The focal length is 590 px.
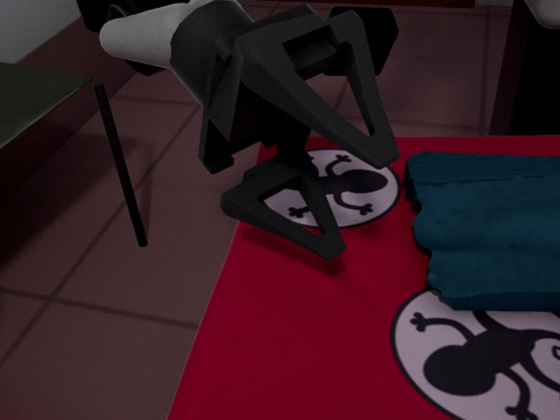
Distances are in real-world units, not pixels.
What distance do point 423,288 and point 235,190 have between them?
15.0 centimetres

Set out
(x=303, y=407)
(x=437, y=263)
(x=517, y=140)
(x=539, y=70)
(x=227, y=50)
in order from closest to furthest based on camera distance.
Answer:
(x=227, y=50) < (x=303, y=407) < (x=437, y=263) < (x=517, y=140) < (x=539, y=70)

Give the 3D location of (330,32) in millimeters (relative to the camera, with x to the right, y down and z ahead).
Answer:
(25, -86, 288)

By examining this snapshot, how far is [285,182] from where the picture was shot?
378 millimetres

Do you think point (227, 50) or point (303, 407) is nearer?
point (227, 50)

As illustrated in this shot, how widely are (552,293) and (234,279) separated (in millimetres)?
211

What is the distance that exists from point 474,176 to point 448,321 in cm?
12.5

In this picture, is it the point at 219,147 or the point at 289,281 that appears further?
the point at 289,281

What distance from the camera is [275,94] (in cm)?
27.6

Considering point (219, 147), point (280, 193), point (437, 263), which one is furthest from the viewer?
point (280, 193)

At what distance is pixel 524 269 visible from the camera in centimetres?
38.5

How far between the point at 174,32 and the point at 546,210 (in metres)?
0.276

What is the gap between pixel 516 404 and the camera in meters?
0.335

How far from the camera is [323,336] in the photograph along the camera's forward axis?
1.251 ft

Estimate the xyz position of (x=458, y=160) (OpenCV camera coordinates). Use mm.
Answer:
(144, -40, 478)

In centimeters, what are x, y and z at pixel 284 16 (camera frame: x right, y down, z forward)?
(0.2, -10.1, 31.1)

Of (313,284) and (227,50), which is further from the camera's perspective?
(313,284)

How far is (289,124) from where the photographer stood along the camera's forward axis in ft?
1.177

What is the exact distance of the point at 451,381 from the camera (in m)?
0.350

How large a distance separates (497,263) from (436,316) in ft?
0.175

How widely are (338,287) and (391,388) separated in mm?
88

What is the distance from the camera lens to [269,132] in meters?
0.393

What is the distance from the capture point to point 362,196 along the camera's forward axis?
499mm
